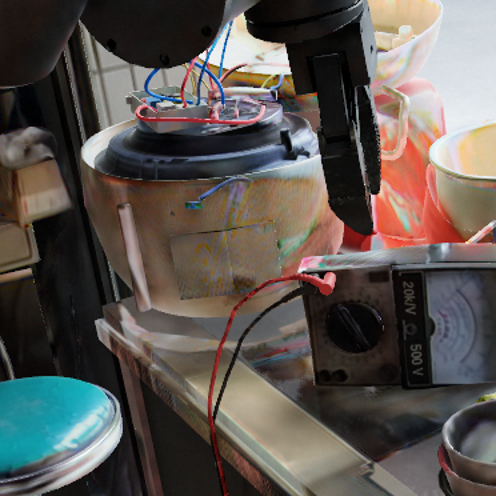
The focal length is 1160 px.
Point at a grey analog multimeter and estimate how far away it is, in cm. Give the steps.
Location: (448, 340)
Edge pixels: (398, 246), (419, 389)
Size in pixels = √((419 − 398)² + (389 − 246)²) = 145 px
Actual size ≈ 11.8 cm
Depth = focal length × actual size ÷ size in pixels = 1160 × 11.8 ÷ 145 = 94.4 cm
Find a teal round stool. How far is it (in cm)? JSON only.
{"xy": [18, 466], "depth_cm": 157.3}
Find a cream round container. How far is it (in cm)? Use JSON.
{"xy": [479, 186], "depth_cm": 105.6}
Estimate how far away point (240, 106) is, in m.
1.109
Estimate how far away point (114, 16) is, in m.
0.571
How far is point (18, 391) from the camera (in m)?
1.762
